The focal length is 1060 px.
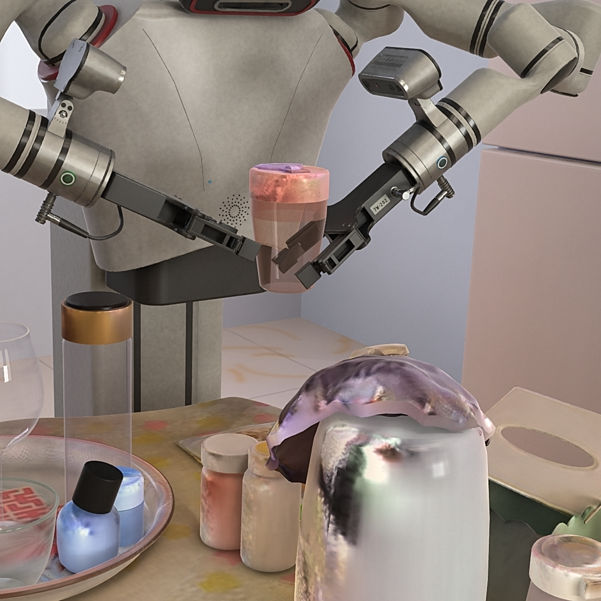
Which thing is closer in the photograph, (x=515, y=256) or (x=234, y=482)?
(x=234, y=482)

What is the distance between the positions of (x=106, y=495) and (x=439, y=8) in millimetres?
720

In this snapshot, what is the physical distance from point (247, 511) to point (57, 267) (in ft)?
2.048

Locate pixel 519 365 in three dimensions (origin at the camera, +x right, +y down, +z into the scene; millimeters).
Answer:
(521, 153, 2509)

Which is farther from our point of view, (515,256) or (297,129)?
(515,256)

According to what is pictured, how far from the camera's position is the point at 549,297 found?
2.414 m

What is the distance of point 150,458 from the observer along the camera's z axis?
112.8 centimetres

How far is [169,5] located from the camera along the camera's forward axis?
1.099m

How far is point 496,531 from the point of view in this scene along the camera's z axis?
0.845m

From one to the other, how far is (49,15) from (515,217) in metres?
1.566

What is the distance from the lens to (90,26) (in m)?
1.085

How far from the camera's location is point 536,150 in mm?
2387

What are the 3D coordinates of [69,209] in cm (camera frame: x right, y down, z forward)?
(-29.6, -11.6, 135.3)

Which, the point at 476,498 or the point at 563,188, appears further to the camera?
the point at 563,188

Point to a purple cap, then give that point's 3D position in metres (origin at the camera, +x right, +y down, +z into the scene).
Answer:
[412, 383], at (0.078, 0.058, 0.731)

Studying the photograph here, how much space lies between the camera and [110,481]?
34.11 inches

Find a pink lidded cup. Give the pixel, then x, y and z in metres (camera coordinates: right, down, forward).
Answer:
(285, 247), at (-0.014, -0.050, 0.996)

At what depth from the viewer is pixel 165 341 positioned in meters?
1.392

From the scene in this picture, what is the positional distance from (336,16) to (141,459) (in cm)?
57.7
